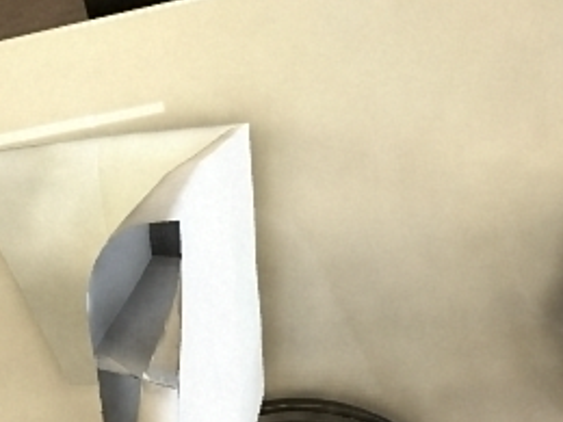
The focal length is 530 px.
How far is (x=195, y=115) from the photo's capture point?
0.224m

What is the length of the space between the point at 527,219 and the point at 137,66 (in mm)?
185

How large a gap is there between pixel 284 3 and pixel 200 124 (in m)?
0.060

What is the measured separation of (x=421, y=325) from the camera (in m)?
0.276

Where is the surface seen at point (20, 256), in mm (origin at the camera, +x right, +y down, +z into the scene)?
(-120, 21, 224)

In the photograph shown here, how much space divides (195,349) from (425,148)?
0.475 ft

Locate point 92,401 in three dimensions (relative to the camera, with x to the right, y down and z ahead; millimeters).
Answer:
(-101, 100, 268)

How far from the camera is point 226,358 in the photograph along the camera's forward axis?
0.619 ft

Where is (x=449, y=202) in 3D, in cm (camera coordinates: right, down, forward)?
(7.0, -0.5, 25.5)

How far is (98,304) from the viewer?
4.77 inches

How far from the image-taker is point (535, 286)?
0.276 meters

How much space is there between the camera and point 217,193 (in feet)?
0.552

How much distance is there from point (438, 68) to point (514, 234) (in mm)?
86

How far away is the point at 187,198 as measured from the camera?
121 mm

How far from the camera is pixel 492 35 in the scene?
0.759 feet

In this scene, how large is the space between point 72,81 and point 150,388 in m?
0.150

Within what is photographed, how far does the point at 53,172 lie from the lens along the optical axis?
21.1 centimetres

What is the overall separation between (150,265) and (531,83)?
0.177 metres
